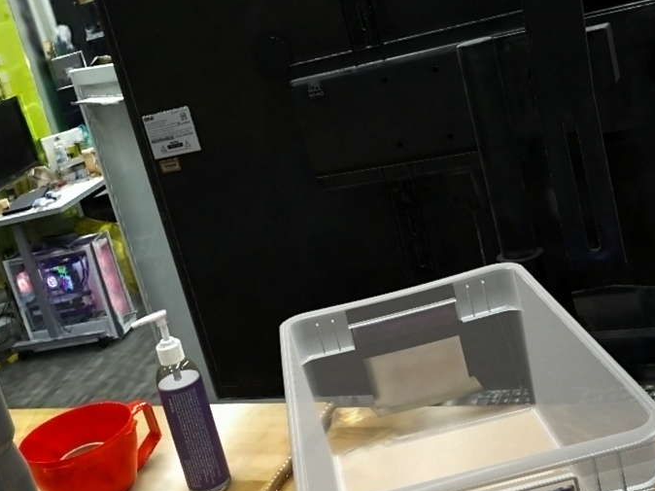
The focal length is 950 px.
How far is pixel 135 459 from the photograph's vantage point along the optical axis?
1094 millimetres

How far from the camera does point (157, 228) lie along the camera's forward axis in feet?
8.994

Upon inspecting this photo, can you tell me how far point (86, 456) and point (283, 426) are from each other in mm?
247

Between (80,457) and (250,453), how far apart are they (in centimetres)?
20.0

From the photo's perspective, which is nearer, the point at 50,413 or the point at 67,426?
the point at 67,426

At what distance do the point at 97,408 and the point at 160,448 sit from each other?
0.095 m

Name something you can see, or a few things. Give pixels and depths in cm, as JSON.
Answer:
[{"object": "purple pump bottle", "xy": [178, 403], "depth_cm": 100.7}, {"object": "clear plastic box", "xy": [505, 451], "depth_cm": 99.6}, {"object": "red cup", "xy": [43, 454], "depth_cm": 112.6}]

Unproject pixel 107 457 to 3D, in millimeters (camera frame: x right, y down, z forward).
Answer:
(-243, 234, 1043)

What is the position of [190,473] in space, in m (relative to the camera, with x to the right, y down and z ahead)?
(-0.149, 0.248, 1.034)

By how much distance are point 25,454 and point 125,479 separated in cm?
12.6

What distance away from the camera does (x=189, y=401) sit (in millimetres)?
1009

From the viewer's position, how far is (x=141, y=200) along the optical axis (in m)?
2.773

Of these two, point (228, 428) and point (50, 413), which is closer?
point (228, 428)

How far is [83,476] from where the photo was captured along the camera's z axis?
1.034 metres

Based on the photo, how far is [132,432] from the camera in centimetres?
108.2

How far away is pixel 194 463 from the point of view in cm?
102.7

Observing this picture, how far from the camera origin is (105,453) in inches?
40.97
